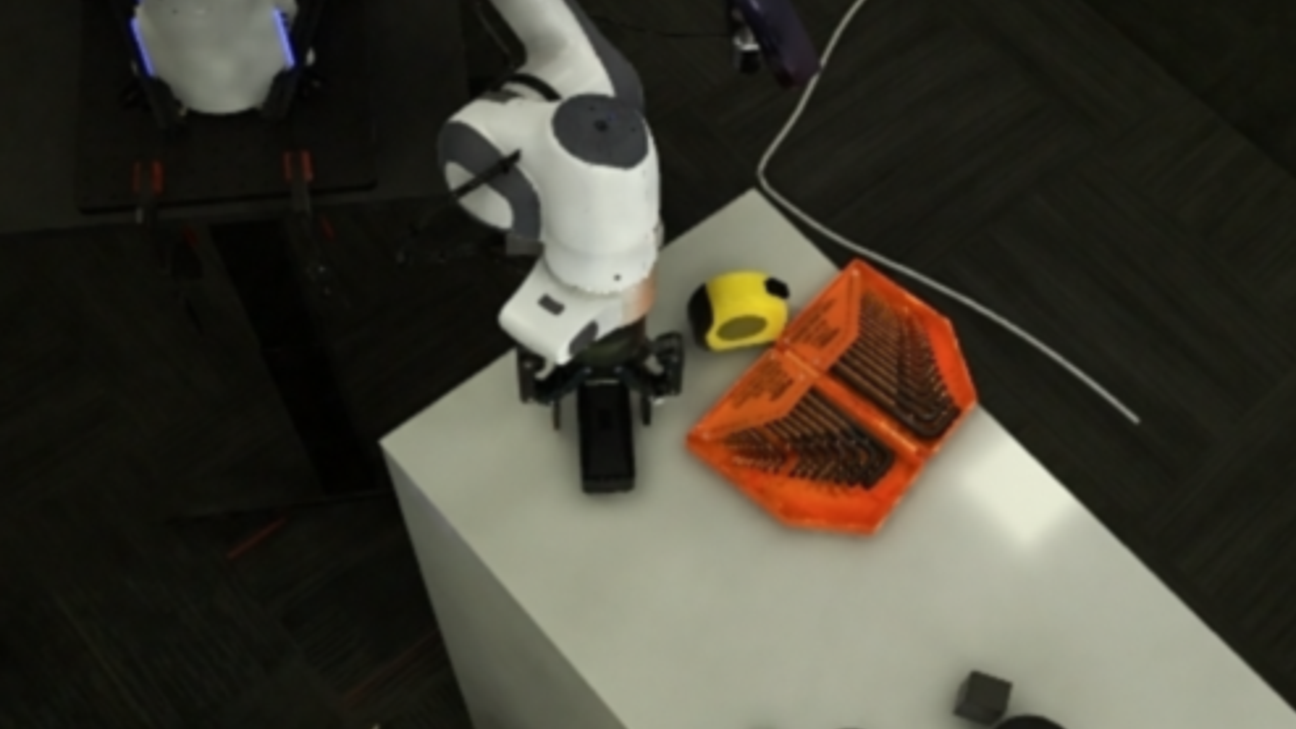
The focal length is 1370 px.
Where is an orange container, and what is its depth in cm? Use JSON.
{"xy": [801, 394], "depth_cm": 129.2}
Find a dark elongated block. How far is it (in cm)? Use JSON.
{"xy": [596, 470], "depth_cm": 121.3}
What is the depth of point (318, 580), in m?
2.231
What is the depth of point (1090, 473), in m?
2.528
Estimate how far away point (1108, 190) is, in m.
2.858
